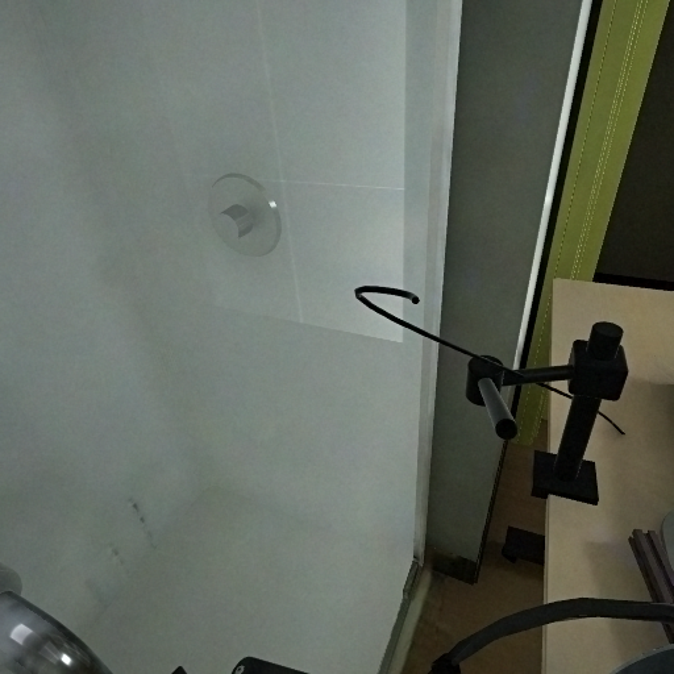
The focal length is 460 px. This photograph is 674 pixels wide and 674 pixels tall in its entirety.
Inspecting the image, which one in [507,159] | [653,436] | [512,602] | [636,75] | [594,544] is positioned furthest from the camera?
[512,602]

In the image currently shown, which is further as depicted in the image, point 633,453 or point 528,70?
point 633,453

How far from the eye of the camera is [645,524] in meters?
0.609

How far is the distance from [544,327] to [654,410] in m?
0.654

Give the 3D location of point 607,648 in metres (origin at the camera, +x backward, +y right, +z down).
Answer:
(-0.496, 0.292, 0.336)

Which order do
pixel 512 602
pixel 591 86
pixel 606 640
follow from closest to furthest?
pixel 606 640
pixel 591 86
pixel 512 602

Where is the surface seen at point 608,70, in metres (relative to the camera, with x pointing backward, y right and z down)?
(-1.011, 0.598, -0.586)

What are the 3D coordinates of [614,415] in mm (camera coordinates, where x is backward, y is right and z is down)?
(-771, 464, 131)

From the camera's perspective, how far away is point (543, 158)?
0.653 metres

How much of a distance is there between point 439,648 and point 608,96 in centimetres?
138.7

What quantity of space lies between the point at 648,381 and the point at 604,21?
2.474 feet

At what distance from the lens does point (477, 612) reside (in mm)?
1234

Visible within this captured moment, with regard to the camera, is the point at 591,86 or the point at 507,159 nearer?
the point at 507,159

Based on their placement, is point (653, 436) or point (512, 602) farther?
point (512, 602)

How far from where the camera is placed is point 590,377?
0.539 metres

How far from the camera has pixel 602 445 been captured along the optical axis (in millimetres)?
720

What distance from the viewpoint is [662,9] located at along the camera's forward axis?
40.61 inches

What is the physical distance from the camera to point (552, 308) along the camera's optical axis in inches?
41.21

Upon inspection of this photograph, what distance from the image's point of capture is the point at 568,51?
577 millimetres

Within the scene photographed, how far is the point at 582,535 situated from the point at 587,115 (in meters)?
0.939

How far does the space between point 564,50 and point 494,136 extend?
0.411 feet

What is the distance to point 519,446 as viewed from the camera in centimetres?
168.4

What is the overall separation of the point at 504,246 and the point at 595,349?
0.267m
